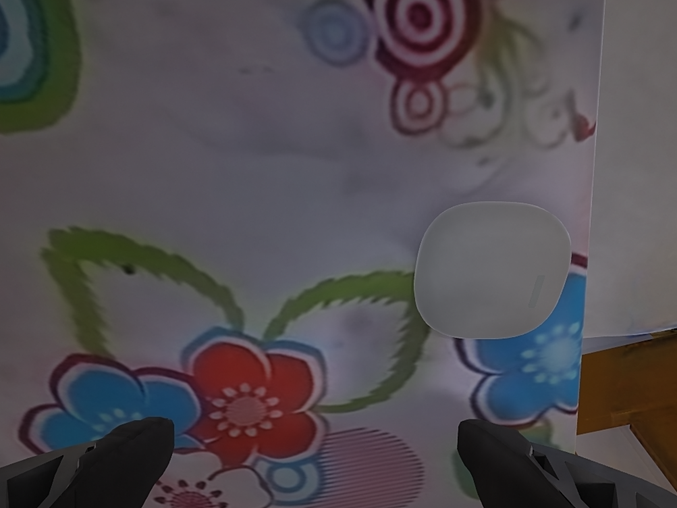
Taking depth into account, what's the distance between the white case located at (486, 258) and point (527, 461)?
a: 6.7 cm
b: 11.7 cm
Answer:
a
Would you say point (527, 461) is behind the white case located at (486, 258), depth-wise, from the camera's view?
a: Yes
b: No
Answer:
b
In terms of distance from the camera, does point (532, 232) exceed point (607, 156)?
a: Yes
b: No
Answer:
b
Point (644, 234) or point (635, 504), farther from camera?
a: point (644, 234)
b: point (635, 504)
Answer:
a
